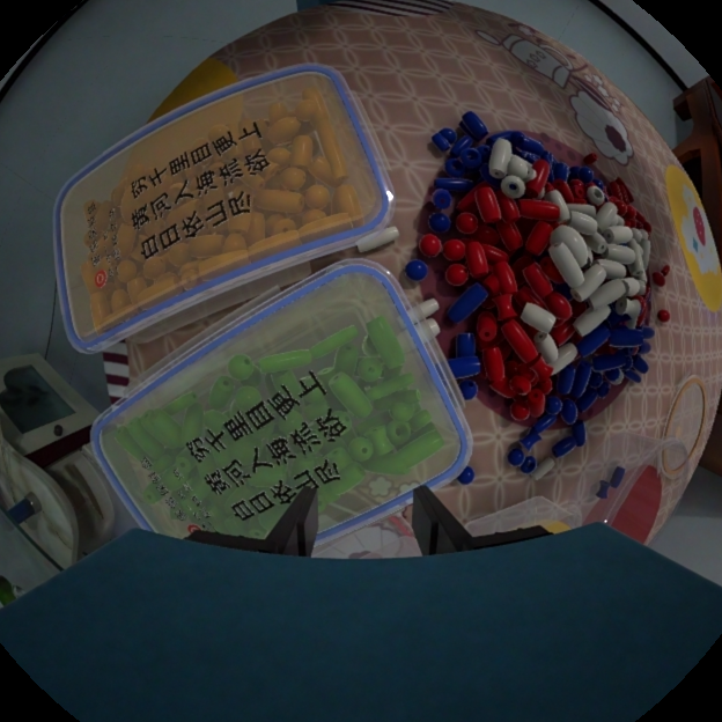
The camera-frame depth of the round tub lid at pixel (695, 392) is 263 millimeters.
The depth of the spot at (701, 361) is 262 millimeters.
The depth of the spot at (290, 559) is 60 millimeters.
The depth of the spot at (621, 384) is 249 millimeters.
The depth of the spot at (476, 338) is 224 millimeters.
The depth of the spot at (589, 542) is 54 millimeters.
